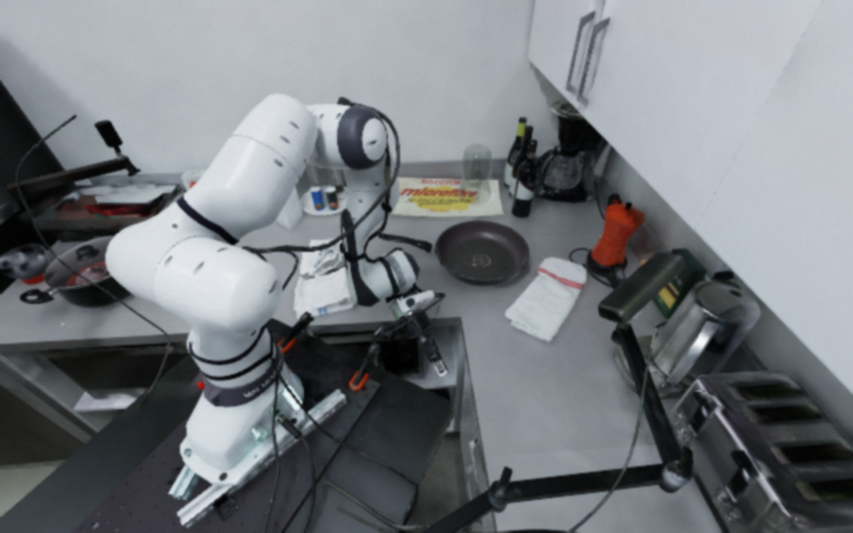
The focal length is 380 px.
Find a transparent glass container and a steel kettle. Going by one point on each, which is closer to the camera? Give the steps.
Transparent glass container: at (479, 193), depth ≈ 150.3 cm
Steel kettle: at (711, 313), depth ≈ 80.4 cm
Depths: 80.4 < 150.3
Closer to the camera: steel kettle
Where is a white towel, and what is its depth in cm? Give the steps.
Pixel: (537, 312)
Opposite edges: (530, 284), (570, 311)
Apparent size = √((570 - 530)² + (311 - 284)²) = 48 px
Actual size ≈ 14.3 cm
Distance = focal length · actual size / apparent size = 380 · 14.3 / 48 = 113.2 cm
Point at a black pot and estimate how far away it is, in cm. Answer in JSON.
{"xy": [75, 297], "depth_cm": 112.7}
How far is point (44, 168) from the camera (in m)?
1.500
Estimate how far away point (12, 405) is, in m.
1.388
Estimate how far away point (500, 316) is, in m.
1.136
